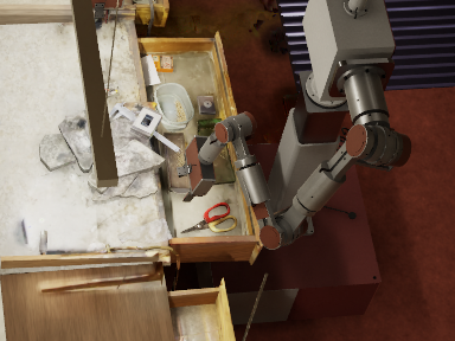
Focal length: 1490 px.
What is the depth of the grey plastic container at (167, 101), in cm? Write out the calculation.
Real size ≈ 15.9 cm
Opposite edges: (163, 84), (184, 129)
Size in the image = √((184 - 163)² + (129 - 84)²) = 50 px
Depth = focal length × real size / size in the image = 1490 × 15.9 / 50 = 473.8 cm
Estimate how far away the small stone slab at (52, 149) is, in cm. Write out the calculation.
Real size ≈ 11.7 cm
Opposite edges: (45, 135), (62, 168)
Size in the image = √((62 - 45)² + (168 - 135)²) = 37 px
Depth = focal length × real size / size in the image = 1490 × 11.7 / 37 = 471.2 cm
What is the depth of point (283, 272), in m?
5.044
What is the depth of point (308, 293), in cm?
505.8
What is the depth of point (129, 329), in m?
4.175
